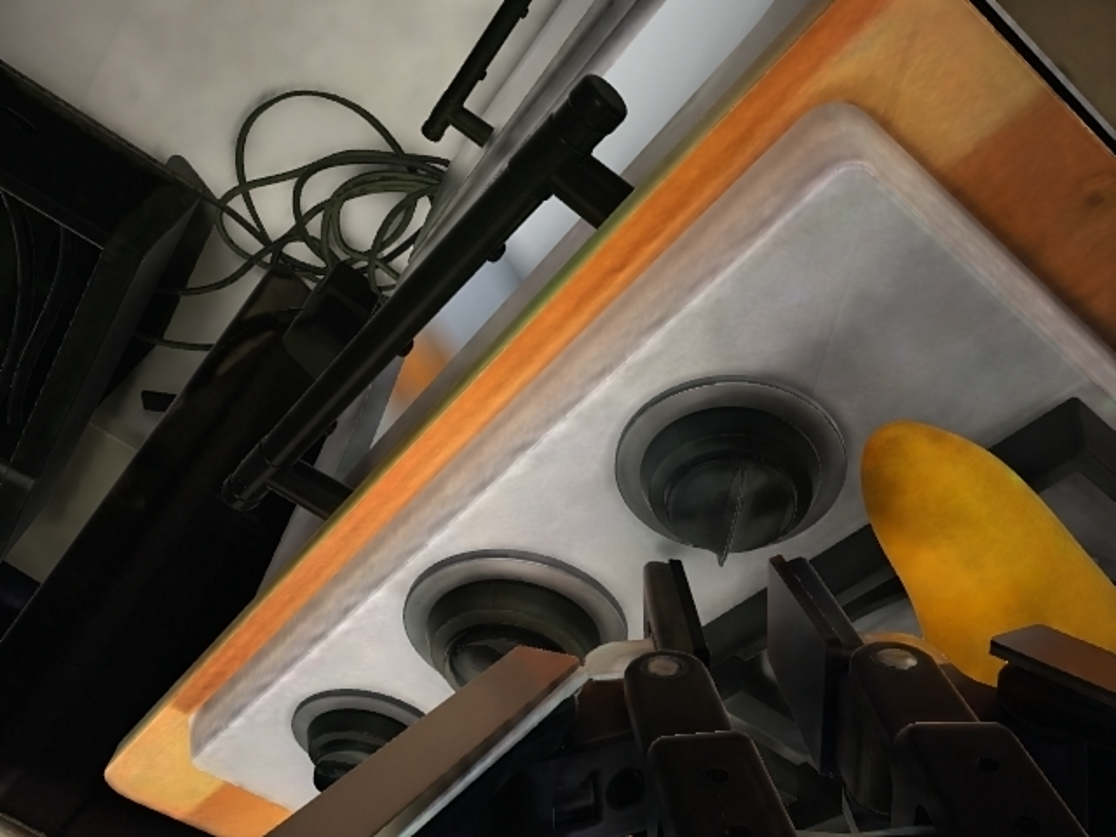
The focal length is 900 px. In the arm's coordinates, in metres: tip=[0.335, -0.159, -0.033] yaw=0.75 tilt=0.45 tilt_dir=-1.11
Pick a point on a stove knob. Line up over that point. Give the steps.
Stove knob: pixel (738, 508)
Spot straight below the gripper: (720, 518)
Error right in the picture ≈ 0.003 m
Error up in the picture ≈ 0.007 m
Picture right, in the arm's axes = (cos(yaw), sin(yaw)) = (cos(0.75), sin(0.75)) = (0.732, 0.682)
Picture up, in the arm's axes = (-sin(yaw), cos(yaw)) = (-0.682, 0.732)
Move = error right * picture right + error up * picture up = 0.003 * (0.732, 0.682) + 0.007 * (-0.682, 0.732) = (-0.003, 0.007) m
Target = tip + move = (0.335, -0.159) + (-0.003, 0.007) = (0.332, -0.152) m
Distance to move = sqrt((-0.003)^2 + 0.007^2) = 0.008 m
Already lined up (within 0.02 m)? 0.008 < 0.02, so yes
